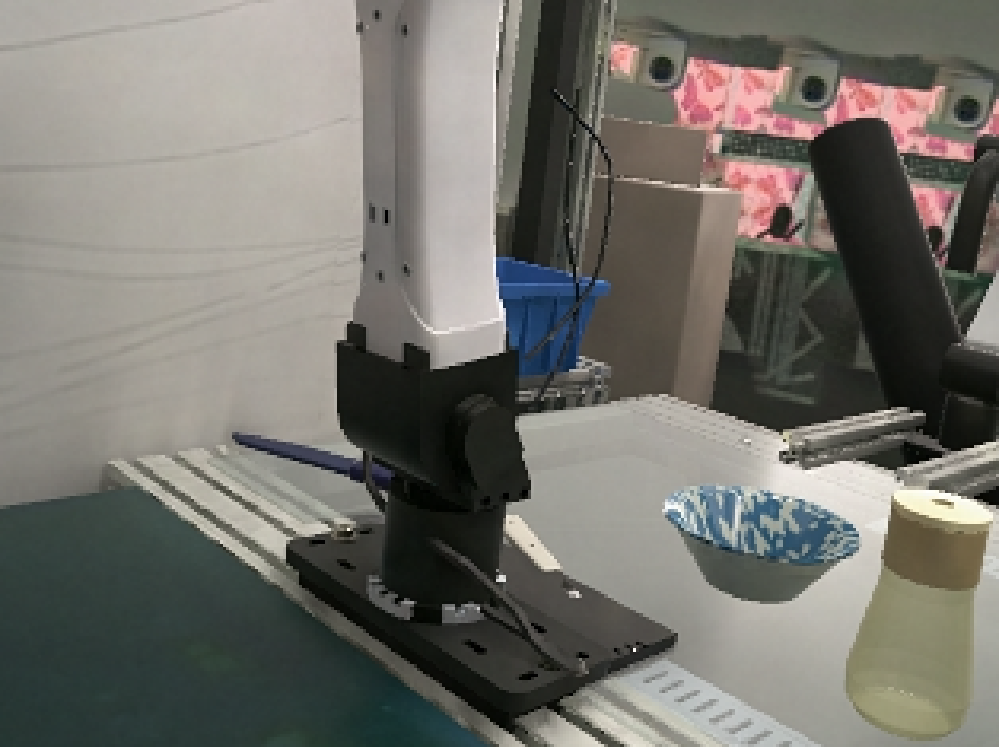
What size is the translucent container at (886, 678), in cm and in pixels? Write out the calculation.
True span ≈ 7.4 cm
Edges: (894, 733), (934, 588)
Span in the image = √((934 - 894)² + (733 - 588)²) = 150 px
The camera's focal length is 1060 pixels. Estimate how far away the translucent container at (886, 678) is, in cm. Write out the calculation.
Depth = focal length · true span / span in the image = 1060 · 7.4 / 150 = 52.3 cm
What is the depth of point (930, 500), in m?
0.524
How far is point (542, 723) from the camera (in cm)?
49.4
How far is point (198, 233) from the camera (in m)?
0.766
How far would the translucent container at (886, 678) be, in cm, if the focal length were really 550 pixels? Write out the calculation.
Depth = focal length · true span / span in the image = 550 · 7.4 / 150 = 27.1 cm
